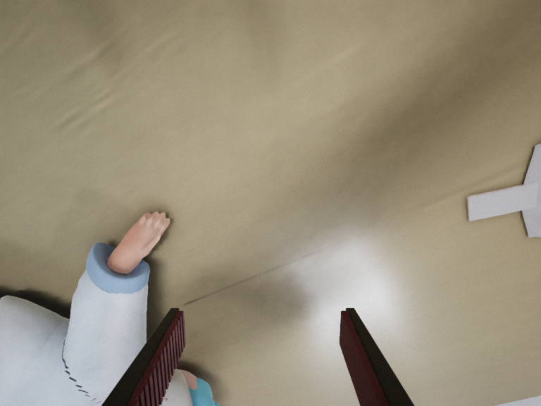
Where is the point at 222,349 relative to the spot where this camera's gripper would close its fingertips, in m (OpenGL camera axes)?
(-0.056, -0.117, -0.191)

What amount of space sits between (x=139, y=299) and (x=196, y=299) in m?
0.08

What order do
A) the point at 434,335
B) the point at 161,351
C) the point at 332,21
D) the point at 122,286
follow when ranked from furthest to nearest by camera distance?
1. the point at 434,335
2. the point at 122,286
3. the point at 332,21
4. the point at 161,351

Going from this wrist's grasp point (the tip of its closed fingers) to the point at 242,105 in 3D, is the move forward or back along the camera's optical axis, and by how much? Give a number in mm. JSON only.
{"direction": "forward", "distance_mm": 33}

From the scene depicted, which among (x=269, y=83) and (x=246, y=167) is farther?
(x=246, y=167)

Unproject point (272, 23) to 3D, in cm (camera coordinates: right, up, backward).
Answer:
(0.1, 11.3, -18.8)

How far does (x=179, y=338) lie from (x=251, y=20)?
7.57 inches

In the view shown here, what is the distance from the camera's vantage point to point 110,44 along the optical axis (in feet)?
0.64

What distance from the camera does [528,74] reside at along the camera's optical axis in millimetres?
202

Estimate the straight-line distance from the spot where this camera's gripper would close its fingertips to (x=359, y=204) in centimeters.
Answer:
13.0

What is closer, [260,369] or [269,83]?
[269,83]

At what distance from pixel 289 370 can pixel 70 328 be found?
10.56 inches

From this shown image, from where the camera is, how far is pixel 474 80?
0.20m

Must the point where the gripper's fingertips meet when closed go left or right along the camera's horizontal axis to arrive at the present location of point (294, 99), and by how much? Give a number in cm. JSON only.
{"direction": "right", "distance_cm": 2.2}

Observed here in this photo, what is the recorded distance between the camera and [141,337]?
0.28 meters

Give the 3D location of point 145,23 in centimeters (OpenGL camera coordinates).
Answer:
(-7.9, 11.4, -18.8)

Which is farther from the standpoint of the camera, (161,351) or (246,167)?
(246,167)

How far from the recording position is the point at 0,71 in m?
0.20

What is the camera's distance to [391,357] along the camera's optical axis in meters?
0.38

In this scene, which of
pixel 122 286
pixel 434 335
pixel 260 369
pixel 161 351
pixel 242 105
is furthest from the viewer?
pixel 260 369

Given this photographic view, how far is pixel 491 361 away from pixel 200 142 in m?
0.45

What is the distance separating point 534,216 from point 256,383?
37.8 cm

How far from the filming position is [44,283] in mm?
311

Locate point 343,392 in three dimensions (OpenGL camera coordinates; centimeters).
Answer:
(10.4, -27.2, -42.5)

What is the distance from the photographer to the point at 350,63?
199 mm

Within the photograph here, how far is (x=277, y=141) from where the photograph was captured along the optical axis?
22.8 cm

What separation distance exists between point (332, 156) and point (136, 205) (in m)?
0.17
